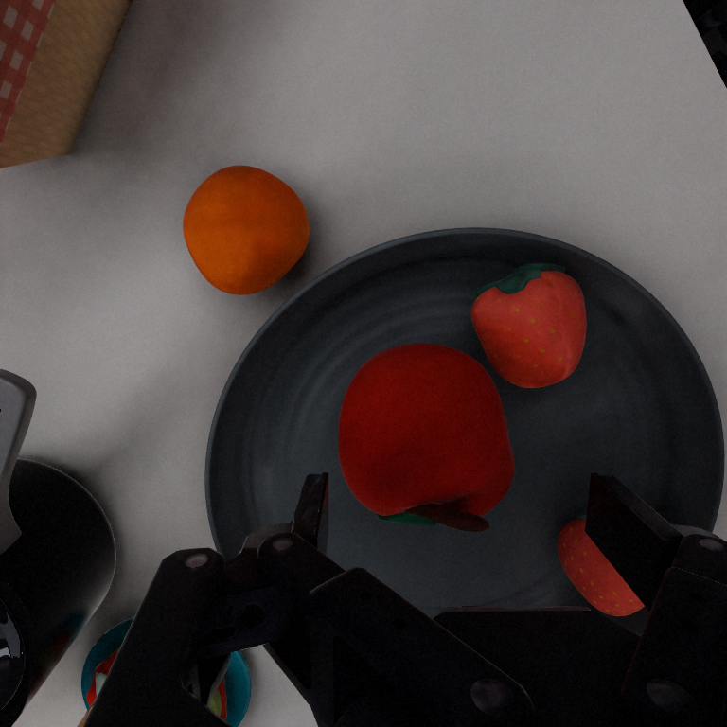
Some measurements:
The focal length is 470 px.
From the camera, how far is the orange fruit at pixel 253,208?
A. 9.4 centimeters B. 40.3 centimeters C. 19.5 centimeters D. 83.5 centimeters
C. 19.5 centimeters
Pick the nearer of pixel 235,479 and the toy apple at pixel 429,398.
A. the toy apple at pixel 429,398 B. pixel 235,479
A. the toy apple at pixel 429,398
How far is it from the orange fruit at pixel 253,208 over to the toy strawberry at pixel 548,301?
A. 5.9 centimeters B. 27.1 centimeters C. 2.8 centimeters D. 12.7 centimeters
D. 12.7 centimeters
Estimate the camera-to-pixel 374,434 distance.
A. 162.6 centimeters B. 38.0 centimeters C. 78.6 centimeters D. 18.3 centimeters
D. 18.3 centimeters
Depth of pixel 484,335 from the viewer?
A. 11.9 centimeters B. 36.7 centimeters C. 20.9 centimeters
C. 20.9 centimeters
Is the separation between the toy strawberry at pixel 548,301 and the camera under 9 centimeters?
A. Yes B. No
B. No
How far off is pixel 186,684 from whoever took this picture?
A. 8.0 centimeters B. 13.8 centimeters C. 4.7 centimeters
A. 8.0 centimeters
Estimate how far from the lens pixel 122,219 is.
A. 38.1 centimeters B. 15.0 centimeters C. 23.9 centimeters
C. 23.9 centimeters
